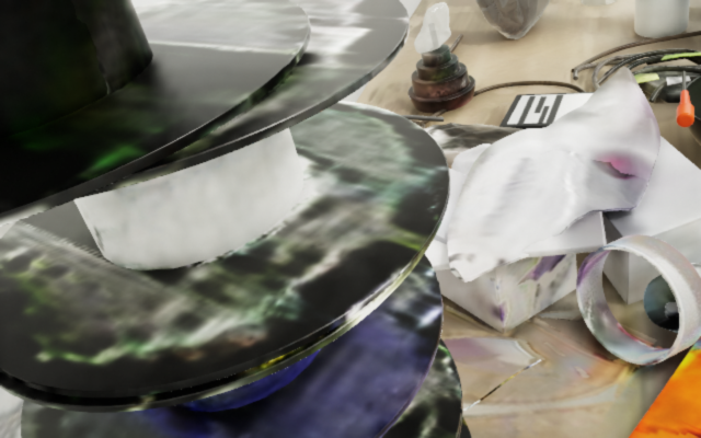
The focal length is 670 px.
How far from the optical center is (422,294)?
318mm

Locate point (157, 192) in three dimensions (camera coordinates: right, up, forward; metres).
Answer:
(-0.067, 0.009, 0.234)

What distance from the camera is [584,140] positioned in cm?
63.6

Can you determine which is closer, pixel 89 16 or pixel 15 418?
pixel 89 16

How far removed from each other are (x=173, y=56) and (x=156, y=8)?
0.289ft

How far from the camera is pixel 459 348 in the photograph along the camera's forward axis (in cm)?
56.7

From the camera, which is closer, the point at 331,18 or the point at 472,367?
the point at 331,18

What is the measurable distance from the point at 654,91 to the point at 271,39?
0.720 m

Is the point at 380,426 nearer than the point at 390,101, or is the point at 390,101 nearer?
the point at 380,426

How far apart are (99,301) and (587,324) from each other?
16.05 inches

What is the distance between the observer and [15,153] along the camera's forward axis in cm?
19.5

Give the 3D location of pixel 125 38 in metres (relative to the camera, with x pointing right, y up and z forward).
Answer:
(-0.076, 0.061, 0.227)

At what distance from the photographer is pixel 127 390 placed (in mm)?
203

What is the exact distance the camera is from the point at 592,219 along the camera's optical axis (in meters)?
0.538

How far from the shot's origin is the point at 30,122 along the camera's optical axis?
0.685 ft

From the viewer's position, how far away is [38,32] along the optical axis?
201mm

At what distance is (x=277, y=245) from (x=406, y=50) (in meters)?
0.981
